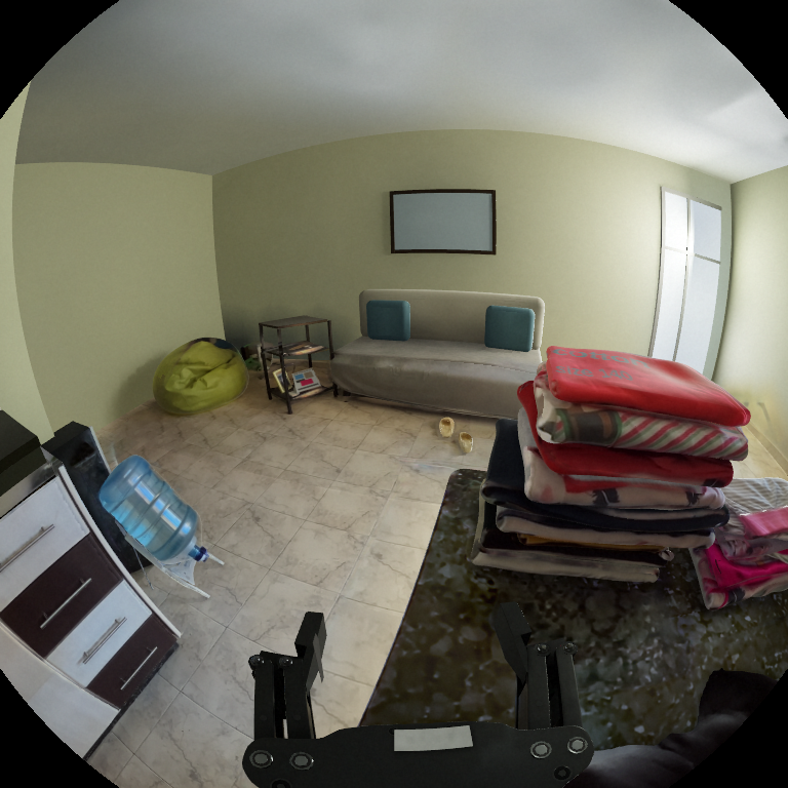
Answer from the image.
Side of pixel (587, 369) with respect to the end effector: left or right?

right

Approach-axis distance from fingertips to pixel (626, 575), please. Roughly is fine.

14 cm

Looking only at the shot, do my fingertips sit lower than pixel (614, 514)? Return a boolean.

true

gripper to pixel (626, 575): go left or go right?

right

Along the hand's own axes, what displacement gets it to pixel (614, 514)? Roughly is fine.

19 cm to the right; 3 cm down; 12 cm forward

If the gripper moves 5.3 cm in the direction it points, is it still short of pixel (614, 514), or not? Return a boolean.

true

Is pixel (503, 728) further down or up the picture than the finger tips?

down

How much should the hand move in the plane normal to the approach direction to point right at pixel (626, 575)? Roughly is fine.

26 cm to the right; 13 cm down

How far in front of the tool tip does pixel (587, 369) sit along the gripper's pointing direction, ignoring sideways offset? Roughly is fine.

18 cm

